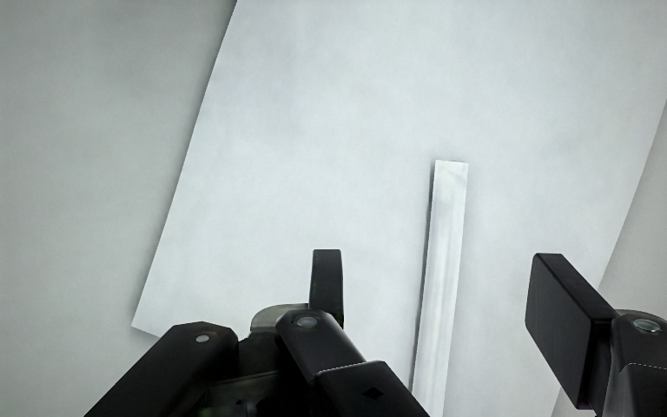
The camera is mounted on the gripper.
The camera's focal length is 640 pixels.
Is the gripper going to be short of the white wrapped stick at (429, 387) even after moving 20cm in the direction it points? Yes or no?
No.

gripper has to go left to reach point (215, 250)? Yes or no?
Yes.

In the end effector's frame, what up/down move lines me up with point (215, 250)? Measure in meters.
0.030 down

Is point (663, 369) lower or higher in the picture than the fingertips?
Lower.

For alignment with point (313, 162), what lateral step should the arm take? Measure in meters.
0.033 left

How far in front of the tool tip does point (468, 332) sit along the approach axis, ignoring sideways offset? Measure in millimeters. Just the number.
85

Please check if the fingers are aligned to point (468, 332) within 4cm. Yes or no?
No.

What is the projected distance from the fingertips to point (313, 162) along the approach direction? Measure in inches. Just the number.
4.3

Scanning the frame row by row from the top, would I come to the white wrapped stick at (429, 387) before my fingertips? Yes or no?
No.

